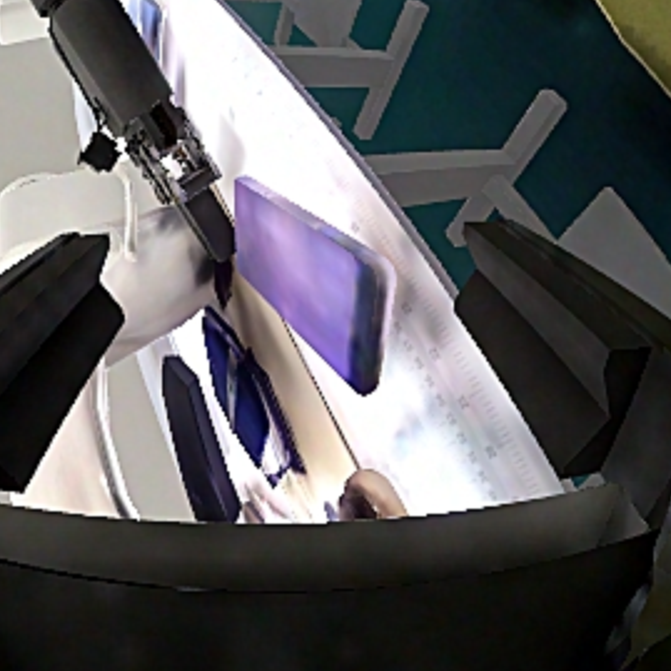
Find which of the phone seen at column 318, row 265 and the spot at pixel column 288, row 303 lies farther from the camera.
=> The spot at pixel column 288, row 303.
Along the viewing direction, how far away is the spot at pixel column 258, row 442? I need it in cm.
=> 41.4 cm.
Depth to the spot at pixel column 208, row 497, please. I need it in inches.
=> 24.1 in.
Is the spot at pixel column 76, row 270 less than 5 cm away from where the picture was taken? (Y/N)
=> N.
